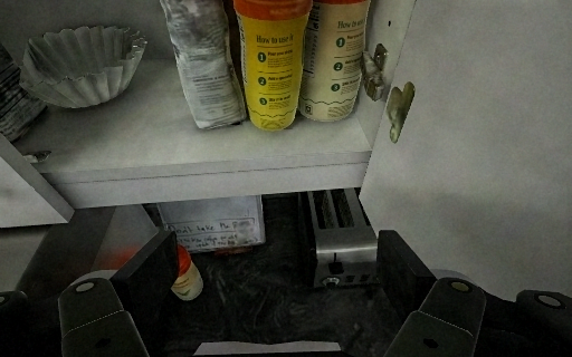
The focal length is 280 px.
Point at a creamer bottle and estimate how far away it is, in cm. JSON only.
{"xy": [191, 285], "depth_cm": 68.0}
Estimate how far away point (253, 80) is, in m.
0.302
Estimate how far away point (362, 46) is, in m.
0.316
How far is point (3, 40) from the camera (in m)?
0.473
